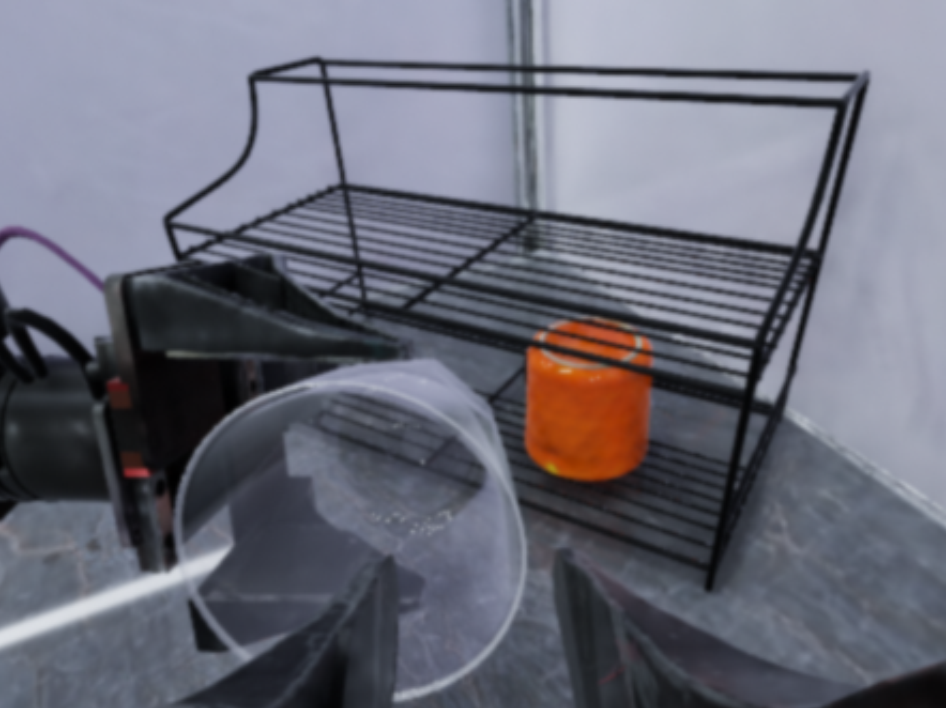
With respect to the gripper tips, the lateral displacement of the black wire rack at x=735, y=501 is 16 cm to the right.
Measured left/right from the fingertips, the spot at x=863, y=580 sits 24 cm to the right.
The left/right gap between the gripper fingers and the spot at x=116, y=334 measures 10 cm to the left.
